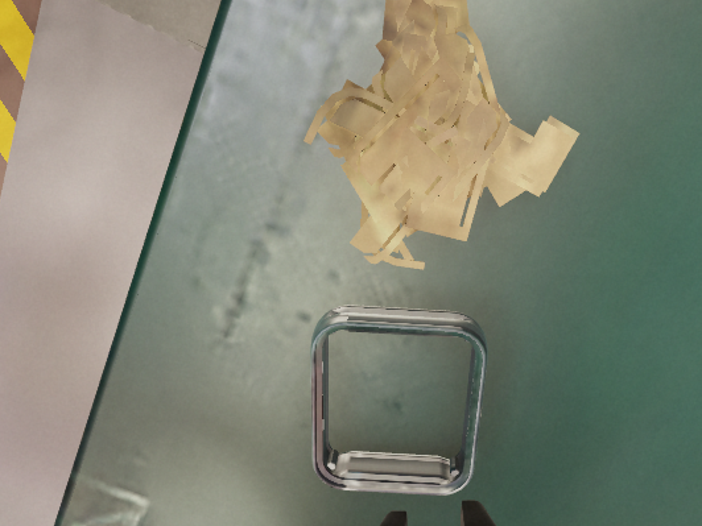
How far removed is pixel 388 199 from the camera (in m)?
0.140

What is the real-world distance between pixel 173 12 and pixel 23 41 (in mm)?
387

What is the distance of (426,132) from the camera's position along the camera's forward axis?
13.6 centimetres

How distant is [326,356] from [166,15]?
587 millimetres

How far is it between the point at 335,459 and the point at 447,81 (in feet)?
0.324

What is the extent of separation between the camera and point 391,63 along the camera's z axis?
0.445 ft

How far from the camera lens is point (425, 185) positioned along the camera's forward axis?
0.446ft

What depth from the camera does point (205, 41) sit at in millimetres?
668

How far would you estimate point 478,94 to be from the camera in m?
0.135

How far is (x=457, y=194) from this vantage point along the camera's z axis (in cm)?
13.8

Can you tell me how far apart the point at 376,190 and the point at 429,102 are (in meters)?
0.021

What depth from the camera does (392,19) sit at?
0.437 feet

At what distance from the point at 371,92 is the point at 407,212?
0.025 meters

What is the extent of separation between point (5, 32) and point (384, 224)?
963 mm

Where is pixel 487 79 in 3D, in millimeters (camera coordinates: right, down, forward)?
(29, -37, 134)

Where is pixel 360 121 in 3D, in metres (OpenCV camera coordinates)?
(0.003, -0.029, 0.136)

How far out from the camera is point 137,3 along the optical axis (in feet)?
2.175

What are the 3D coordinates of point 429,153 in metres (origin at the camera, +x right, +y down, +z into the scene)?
(0.017, -0.022, 0.134)
